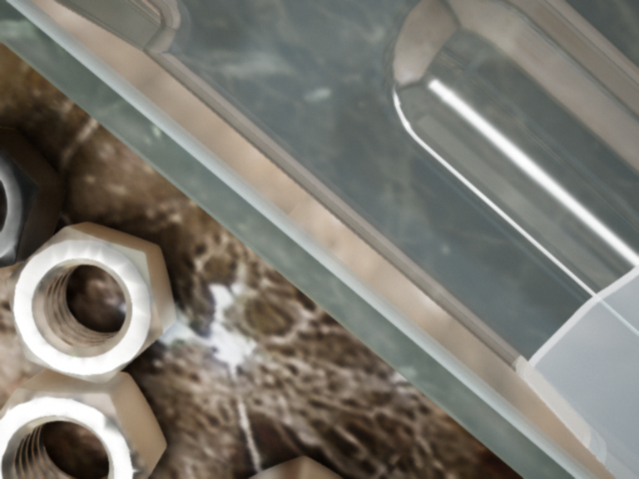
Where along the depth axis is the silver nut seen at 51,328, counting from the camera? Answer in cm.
9.6 centimeters
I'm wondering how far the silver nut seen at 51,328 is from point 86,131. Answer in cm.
3.1 centimeters
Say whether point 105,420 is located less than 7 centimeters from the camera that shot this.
no
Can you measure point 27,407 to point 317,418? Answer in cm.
4.4 centimeters
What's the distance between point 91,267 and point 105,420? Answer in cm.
2.5 centimeters
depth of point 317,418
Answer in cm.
10.7 centimeters
